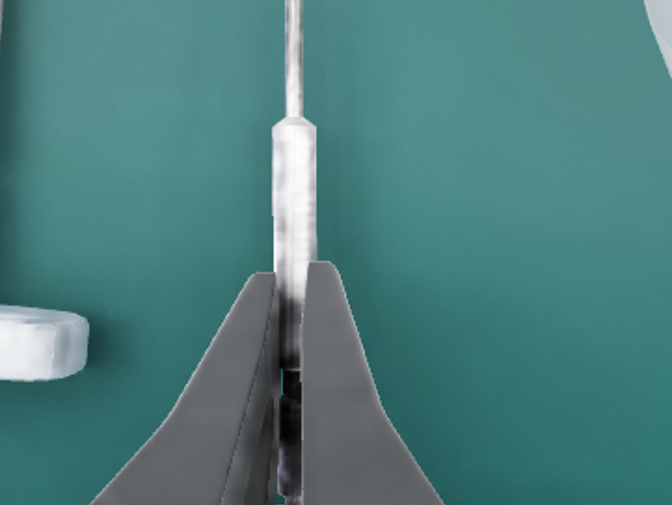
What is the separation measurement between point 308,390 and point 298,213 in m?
0.037

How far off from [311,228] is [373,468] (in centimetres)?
5.0

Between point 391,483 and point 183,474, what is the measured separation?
0.019m

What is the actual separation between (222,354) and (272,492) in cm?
2.6

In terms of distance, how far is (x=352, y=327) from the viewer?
113 mm

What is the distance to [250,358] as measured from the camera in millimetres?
111

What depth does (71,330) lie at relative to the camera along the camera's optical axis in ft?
0.472

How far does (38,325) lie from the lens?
14.0 centimetres

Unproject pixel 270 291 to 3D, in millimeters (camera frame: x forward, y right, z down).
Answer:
(125, -8, 5)

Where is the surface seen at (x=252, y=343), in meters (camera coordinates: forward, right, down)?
(0.114, -0.009, 0.010)

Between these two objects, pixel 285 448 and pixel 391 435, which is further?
pixel 285 448

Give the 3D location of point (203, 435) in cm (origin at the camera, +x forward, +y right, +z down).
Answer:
(9.9, -1.3, 1.8)

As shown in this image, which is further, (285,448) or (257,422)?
(285,448)

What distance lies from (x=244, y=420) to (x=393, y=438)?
0.017 metres

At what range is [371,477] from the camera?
88 mm

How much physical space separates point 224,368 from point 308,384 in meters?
0.012

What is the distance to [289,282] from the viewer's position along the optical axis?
0.133 m

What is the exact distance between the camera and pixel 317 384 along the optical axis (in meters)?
0.102

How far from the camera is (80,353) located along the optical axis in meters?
0.148

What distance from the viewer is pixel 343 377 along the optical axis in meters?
0.103
